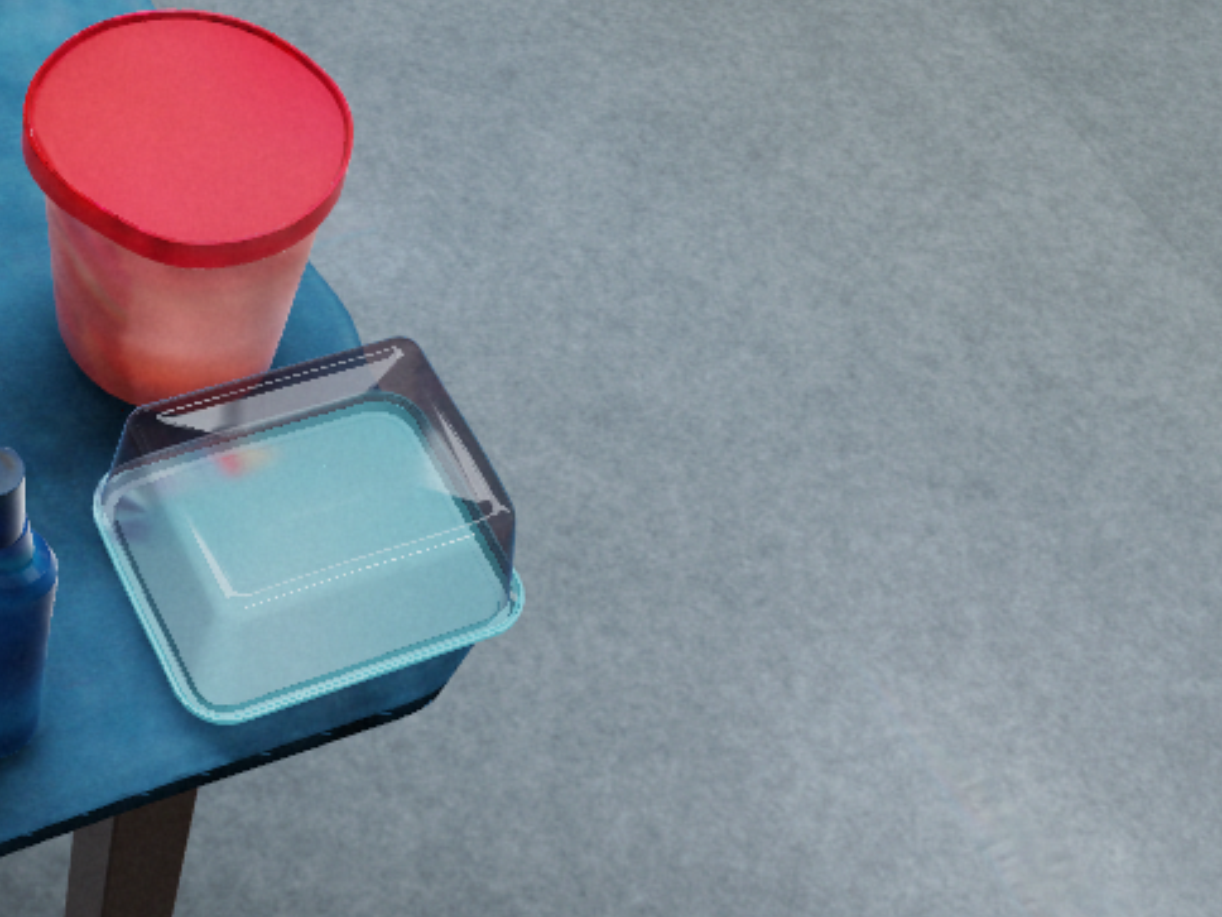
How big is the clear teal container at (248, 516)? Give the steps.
Physical size ≈ 14.1 cm
Opposite edges: (127, 580), (489, 458)
Size in pixels = √((489 - 127)² + (580 - 458)²) = 382 px
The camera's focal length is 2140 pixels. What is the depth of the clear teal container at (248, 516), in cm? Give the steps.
Depth = focal length · physical size / size in pixels = 2140 · 14.1 / 382 = 79.0 cm
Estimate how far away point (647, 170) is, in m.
2.06
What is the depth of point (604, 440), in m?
1.86
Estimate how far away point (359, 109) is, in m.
2.05
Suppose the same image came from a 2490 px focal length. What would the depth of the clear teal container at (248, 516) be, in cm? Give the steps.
Depth = focal length · physical size / size in pixels = 2490 · 14.1 / 382 = 91.9 cm
